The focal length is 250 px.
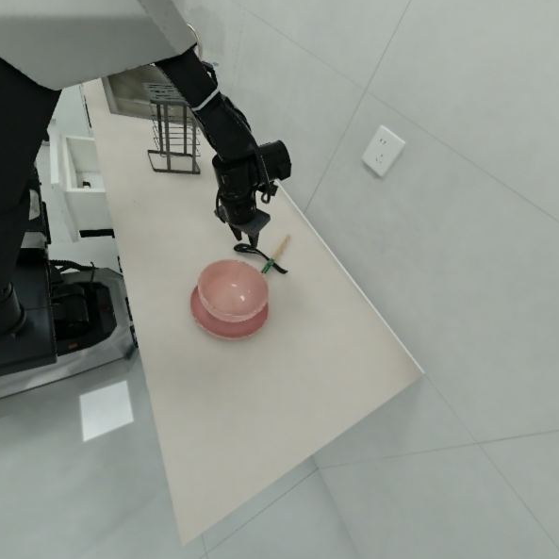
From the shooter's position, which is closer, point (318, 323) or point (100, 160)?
point (318, 323)

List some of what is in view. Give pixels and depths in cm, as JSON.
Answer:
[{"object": "dark gray rack", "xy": [162, 94], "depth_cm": 67.0}, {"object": "pink bowl", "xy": [236, 300], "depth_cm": 55.9}]

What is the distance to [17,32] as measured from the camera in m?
0.178

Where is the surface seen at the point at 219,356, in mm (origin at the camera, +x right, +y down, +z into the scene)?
(-117, 151, 476)

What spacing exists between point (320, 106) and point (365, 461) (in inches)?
46.76

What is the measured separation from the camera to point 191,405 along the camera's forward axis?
1.341 ft

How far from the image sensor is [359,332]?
25.22 inches

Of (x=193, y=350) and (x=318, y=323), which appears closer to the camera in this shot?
(x=193, y=350)

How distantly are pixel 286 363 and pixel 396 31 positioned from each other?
76.6 cm

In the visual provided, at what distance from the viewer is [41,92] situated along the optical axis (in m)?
0.219

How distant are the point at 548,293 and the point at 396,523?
84.8cm

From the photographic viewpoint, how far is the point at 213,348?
0.483 meters

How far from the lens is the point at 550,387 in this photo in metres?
0.440

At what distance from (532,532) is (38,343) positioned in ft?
3.338

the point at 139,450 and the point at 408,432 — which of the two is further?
the point at 139,450

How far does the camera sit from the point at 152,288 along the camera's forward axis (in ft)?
1.706

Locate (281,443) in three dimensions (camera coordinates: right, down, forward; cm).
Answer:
(0.3, 28.1, 41.8)

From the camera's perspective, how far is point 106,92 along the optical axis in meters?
1.000
